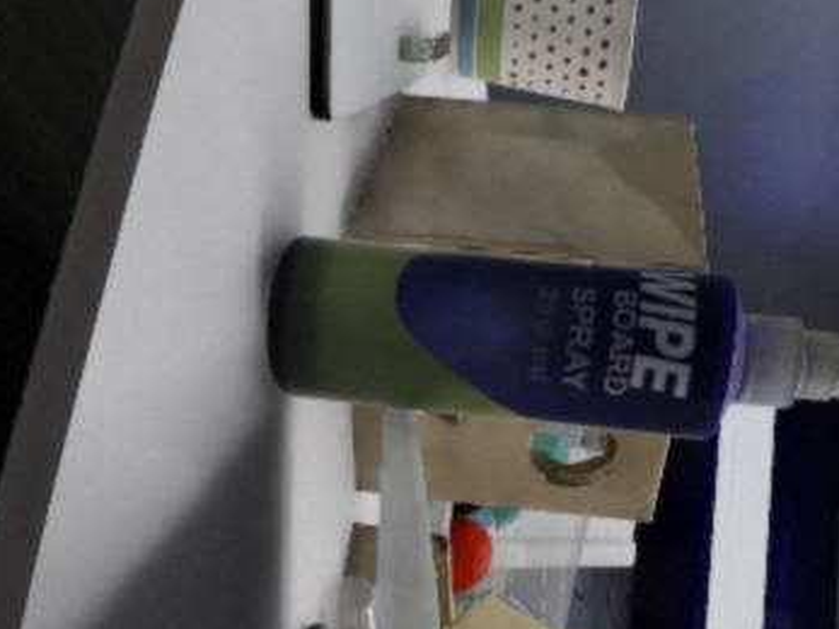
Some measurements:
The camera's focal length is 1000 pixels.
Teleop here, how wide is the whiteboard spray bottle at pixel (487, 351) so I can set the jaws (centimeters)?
About 4.8 cm
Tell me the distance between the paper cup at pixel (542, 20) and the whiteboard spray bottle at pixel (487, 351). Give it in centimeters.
About 40.4 cm
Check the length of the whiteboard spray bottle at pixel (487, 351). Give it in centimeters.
About 13.9 cm
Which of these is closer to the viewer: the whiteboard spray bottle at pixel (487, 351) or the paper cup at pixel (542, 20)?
The whiteboard spray bottle
